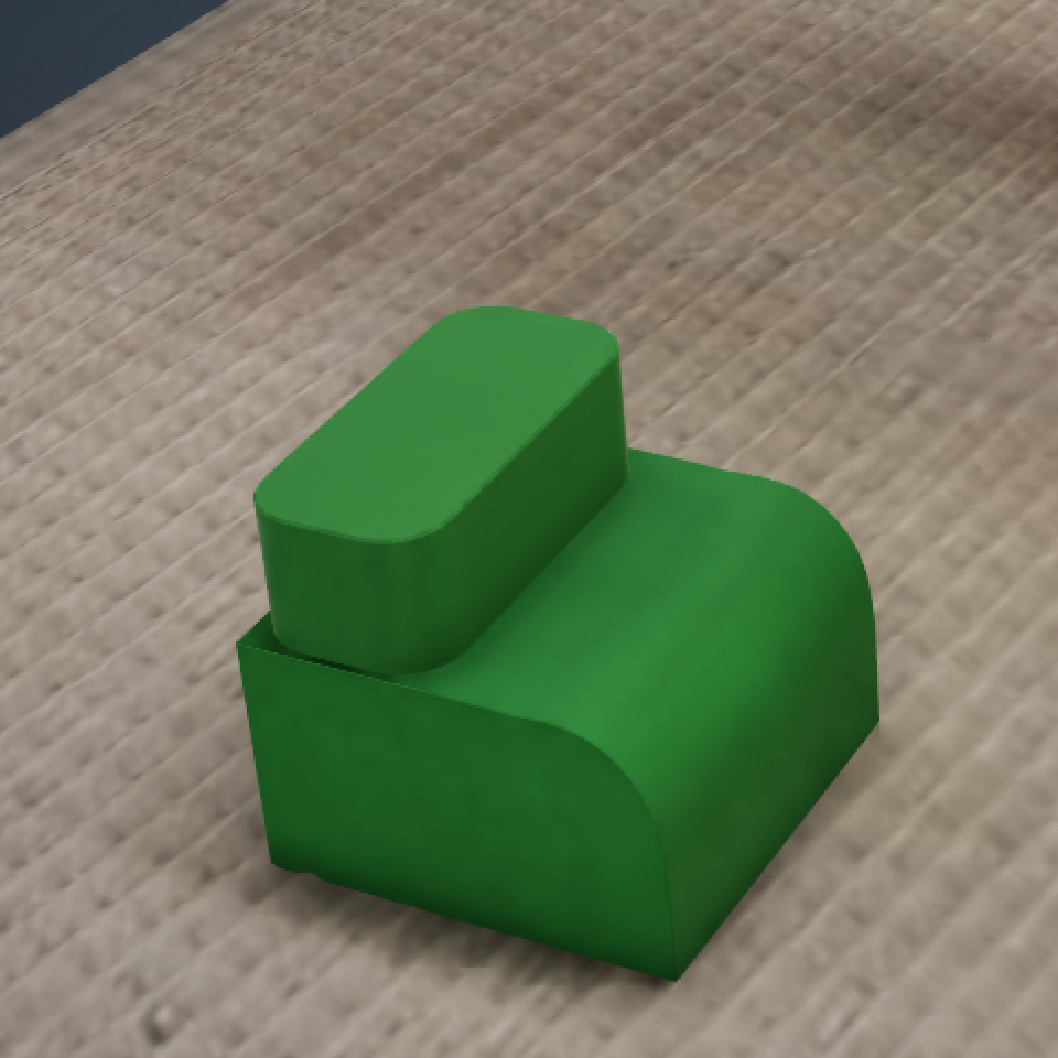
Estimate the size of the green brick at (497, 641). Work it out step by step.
Actual span ≈ 8.4 cm
Edges: (274, 467), (773, 857)
Span in the image = √((773 - 274)² + (857 - 467)²) = 633 px
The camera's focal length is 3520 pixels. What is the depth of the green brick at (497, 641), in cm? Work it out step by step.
Depth = focal length × actual span / span in the image = 3520 × 8.4 / 633 = 46.7 cm
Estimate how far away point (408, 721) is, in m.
0.452
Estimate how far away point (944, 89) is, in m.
0.664
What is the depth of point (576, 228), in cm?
62.8
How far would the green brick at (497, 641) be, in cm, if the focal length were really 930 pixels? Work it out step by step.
Depth = focal length × actual span / span in the image = 930 × 8.4 / 633 = 12.3 cm
